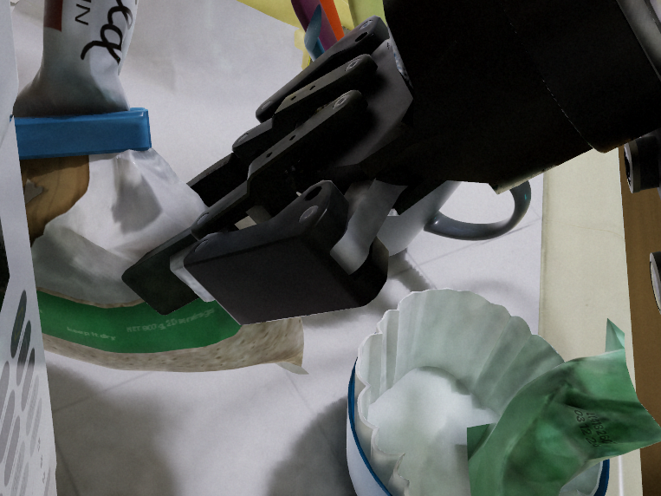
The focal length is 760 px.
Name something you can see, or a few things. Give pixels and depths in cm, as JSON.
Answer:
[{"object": "green packet", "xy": [564, 434], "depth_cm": 29.6}]

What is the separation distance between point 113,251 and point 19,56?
28.9cm

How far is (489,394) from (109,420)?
0.601 ft

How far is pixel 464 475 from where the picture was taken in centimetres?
35.3

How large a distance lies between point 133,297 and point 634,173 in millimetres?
178

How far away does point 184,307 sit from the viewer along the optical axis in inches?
10.67

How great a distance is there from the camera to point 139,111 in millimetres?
265

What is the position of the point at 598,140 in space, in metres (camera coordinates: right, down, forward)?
(0.068, -0.027, 0.192)

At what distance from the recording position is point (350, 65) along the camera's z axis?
0.24 meters

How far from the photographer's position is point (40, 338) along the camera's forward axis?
19.9 centimetres

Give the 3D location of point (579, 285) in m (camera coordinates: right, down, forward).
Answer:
(0.153, 0.023, 0.462)

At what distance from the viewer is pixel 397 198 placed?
203 millimetres

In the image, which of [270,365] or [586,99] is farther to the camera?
[270,365]

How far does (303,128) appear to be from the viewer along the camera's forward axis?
8.80 inches

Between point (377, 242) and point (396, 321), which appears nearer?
point (377, 242)

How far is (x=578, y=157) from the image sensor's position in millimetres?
548

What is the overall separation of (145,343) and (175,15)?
0.948ft

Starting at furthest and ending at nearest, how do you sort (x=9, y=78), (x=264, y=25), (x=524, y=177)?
(x=264, y=25) → (x=524, y=177) → (x=9, y=78)
